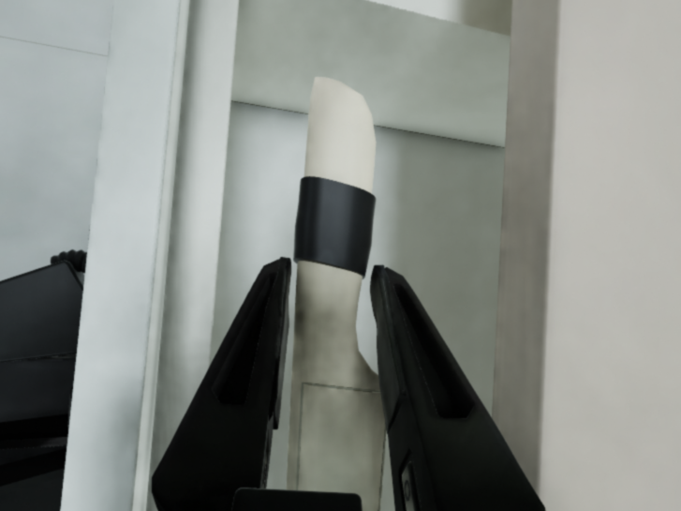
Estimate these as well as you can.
Operator: Answer this for the image: point (421, 71) closer to the camera than point (586, 368)?
[A] No
[B] Yes
Robot: [A]
Operator: point (418, 12) further than 30 centimetres from cam
[A] No
[B] Yes
Robot: [A]
Operator: Work out how far point (451, 439) is from the camera's viewpoint.
[A] 7.2 centimetres
[B] 3.4 centimetres
Robot: [A]
Operator: Give the depth of the white knife located at (335, 157) relative to the camera.
[A] 44.7 centimetres
[B] 22.5 centimetres
[C] 88.7 centimetres
[D] 11.3 centimetres
Robot: [D]
